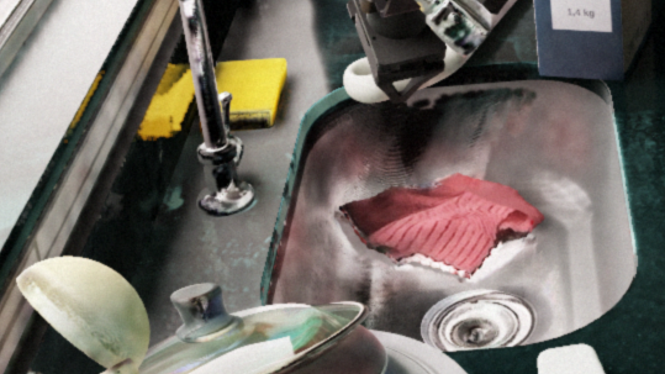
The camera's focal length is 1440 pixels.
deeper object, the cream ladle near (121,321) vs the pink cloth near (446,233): the pink cloth
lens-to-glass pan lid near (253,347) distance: 36.2 inches
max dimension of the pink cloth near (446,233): 7.4 inches
